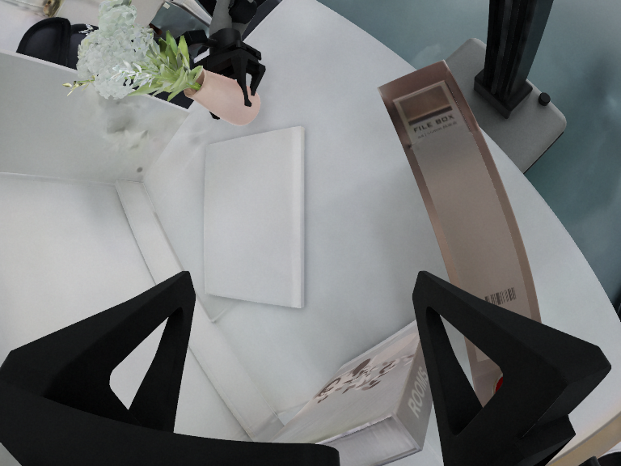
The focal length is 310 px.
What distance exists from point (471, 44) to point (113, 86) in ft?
3.627

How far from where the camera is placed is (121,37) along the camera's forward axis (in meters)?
0.230

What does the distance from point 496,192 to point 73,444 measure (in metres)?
0.223

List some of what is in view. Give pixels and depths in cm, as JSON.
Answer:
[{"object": "pink vase", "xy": [230, 103], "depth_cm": 41.0}, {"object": "white rectangular slab", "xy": [258, 234], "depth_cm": 52.2}, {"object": "brown file box", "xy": [466, 201], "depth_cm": 18.3}]

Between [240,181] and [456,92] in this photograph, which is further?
[240,181]

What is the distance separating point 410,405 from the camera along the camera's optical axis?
0.192 meters

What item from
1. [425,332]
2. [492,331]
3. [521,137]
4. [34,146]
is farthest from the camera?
[521,137]

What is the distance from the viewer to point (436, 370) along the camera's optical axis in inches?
3.71

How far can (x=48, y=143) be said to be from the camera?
1.393 ft

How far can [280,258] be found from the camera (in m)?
0.503

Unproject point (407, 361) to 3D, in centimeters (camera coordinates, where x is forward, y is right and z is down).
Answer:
(25.6, 8.9, 11.7)

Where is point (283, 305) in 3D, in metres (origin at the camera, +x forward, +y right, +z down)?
(0.500, -0.045, 0.120)

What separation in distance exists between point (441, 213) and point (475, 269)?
4.4 cm

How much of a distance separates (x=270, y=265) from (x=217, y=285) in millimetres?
130

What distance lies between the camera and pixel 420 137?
0.196 m

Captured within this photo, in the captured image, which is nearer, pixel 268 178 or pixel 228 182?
pixel 268 178

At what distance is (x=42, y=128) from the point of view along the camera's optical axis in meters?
0.393

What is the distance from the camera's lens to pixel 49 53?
1.785 feet
